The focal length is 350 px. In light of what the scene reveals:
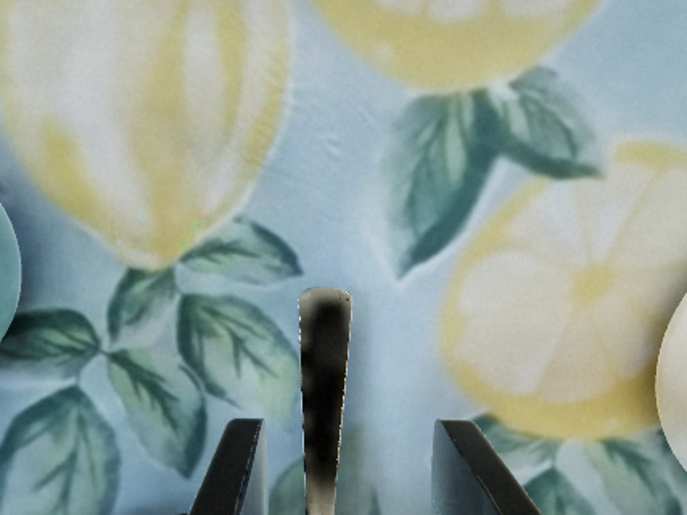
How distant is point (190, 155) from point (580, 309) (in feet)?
0.344

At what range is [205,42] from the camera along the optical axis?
0.078 metres

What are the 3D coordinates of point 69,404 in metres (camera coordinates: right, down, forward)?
(-0.071, 0.038, 0.085)

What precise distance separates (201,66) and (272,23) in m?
0.019

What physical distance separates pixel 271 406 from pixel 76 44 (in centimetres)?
9.9

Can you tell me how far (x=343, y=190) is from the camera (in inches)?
3.33

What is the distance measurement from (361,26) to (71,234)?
8.5cm

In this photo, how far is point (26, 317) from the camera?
82 millimetres

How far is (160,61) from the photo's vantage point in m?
0.078

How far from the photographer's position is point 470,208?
87 millimetres

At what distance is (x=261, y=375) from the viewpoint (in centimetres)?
8.8

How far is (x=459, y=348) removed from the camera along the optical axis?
92mm

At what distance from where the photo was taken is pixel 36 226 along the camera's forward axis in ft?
0.262

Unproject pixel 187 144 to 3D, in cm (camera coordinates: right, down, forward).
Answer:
(-3.8, -2.7, 8.1)
